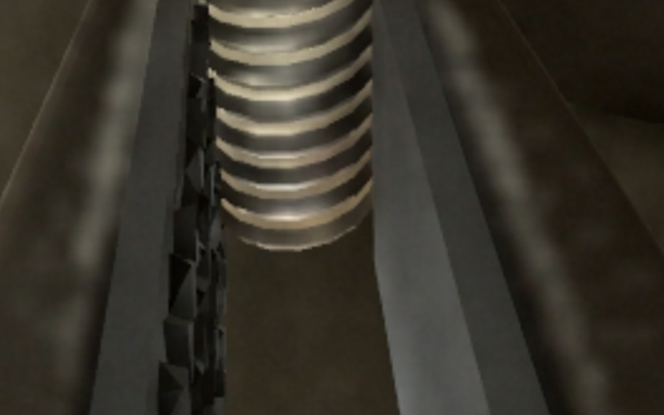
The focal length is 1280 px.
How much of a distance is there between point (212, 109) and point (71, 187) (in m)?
0.028

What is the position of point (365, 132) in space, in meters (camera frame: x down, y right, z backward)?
(-0.005, 0.002, -0.092)

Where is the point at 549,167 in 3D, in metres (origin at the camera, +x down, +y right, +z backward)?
(-0.002, 0.010, -0.058)

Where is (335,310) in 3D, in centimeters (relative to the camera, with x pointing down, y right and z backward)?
(1.1, 0.0, -14.2)

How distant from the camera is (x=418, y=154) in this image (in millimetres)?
63

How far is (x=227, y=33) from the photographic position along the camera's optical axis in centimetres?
8.3

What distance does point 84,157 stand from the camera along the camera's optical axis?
2.37 inches

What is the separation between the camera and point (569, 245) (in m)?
0.053

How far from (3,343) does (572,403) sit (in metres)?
0.021

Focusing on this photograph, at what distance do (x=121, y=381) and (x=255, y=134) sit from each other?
4.3cm

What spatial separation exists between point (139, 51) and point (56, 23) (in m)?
0.060

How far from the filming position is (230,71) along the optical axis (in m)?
0.085

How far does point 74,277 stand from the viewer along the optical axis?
51 millimetres

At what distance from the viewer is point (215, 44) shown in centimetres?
8.7

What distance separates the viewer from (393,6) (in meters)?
0.079

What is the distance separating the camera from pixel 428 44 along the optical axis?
0.076 metres
